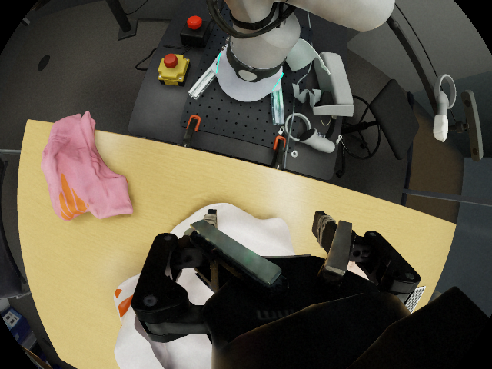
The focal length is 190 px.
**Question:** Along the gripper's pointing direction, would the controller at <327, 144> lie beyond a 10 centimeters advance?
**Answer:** Yes

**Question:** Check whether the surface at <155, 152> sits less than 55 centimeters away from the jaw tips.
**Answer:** Yes

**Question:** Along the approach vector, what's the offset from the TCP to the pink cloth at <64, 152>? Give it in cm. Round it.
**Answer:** 10

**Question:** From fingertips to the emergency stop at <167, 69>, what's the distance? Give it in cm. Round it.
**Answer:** 43

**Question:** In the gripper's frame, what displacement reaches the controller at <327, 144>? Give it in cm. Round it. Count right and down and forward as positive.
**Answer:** (23, -4, 32)

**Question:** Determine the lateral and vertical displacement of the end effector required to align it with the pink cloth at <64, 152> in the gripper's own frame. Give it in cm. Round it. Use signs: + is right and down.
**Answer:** (-34, -7)

